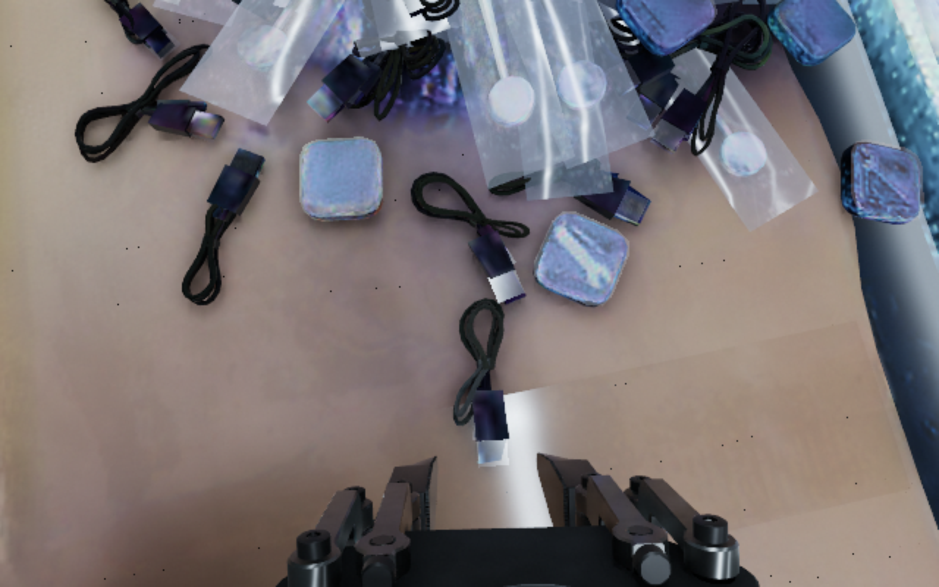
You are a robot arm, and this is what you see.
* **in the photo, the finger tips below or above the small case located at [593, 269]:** below
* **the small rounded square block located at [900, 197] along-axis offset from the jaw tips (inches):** 2
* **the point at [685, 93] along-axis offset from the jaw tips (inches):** 2
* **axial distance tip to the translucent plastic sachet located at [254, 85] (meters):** 0.02
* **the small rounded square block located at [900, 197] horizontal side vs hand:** right
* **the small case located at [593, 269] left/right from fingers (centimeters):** right 5
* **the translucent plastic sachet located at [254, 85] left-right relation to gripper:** left
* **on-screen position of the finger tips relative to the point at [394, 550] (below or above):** above
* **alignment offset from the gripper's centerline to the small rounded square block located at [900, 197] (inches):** right 8 and up 5
